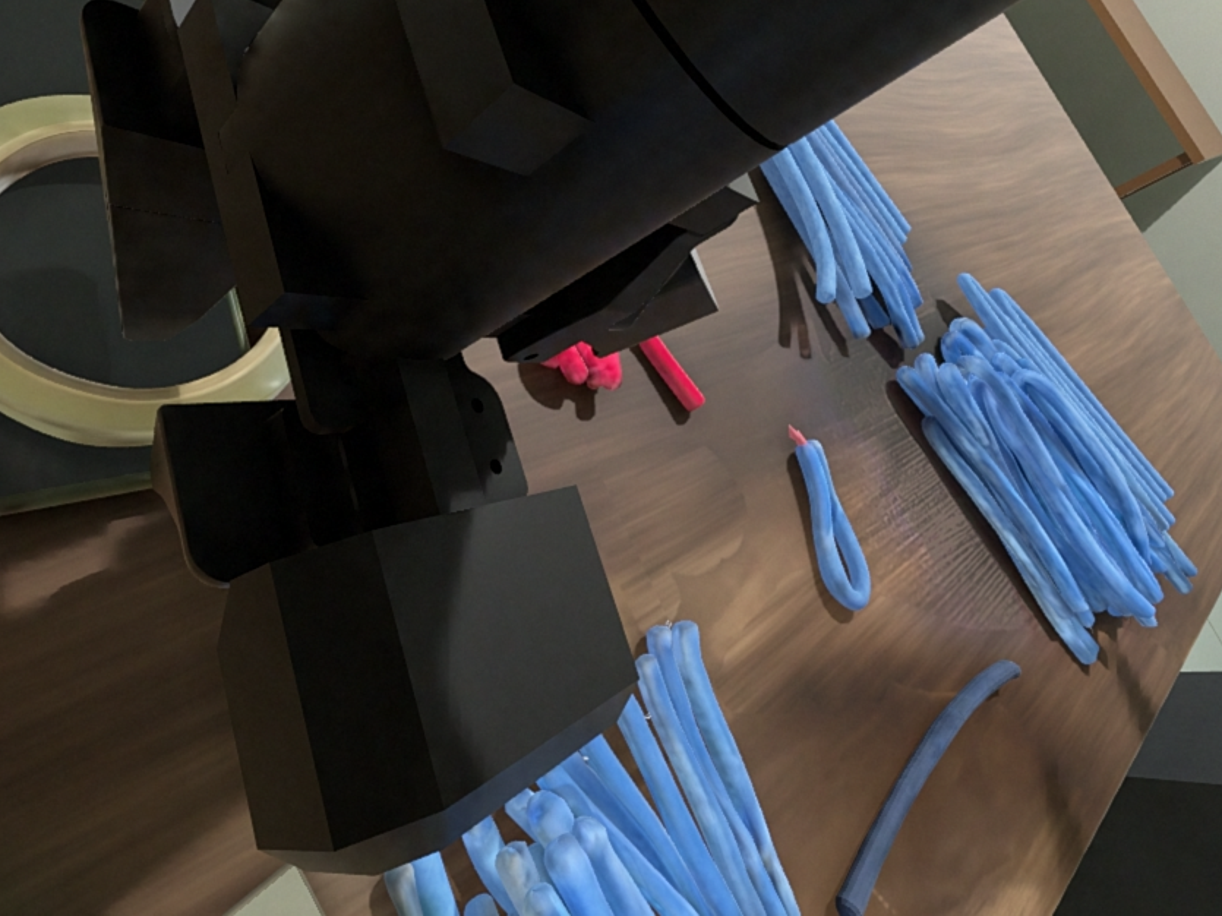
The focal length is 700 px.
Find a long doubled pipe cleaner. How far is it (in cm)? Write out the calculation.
Pixel: (988, 439)
Endpoints: (944, 363), (1028, 510)
Size in pixels = sqrt((1028 - 944)^2 + (510 - 363)^2) = 169 px
True size: about 8.8 cm
Depth = focal length * true size / size in pixels = 700 * 8.8 / 169 = 36.4 cm
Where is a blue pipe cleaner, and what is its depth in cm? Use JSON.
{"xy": [660, 710], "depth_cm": 23.0}
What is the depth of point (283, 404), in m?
0.12
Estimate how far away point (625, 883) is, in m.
0.19
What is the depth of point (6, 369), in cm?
16.3
